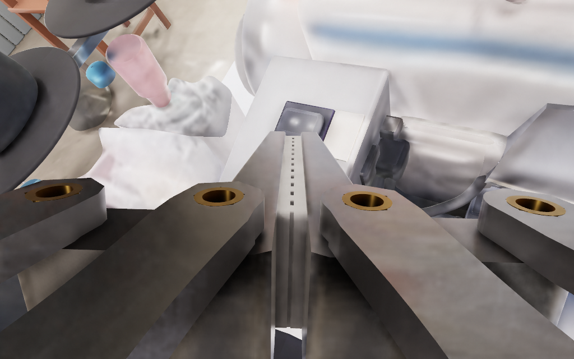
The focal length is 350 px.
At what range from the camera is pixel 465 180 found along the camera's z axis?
0.172 m

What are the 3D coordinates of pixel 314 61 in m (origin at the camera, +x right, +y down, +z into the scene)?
(0.013, -0.055, 0.163)

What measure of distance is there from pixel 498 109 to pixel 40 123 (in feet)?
0.775

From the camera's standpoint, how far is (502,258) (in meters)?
0.039

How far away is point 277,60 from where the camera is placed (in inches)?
6.79

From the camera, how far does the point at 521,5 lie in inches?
4.29

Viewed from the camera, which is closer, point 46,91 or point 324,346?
point 324,346

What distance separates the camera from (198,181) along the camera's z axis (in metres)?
0.320

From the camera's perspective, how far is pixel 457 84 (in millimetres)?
139

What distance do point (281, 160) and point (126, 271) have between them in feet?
0.163

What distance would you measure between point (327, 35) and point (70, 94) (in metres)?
0.157

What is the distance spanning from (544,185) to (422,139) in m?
0.052

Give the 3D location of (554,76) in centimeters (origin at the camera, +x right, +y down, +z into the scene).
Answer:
(9.0, -3.5, 11.7)

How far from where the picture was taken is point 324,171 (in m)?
0.067

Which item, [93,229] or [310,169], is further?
[310,169]

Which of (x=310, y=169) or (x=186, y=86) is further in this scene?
(x=186, y=86)

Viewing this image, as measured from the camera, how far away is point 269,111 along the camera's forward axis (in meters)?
0.165

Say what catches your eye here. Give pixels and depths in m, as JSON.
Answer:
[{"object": "pink bottle", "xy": [144, 70], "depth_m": 0.303}]
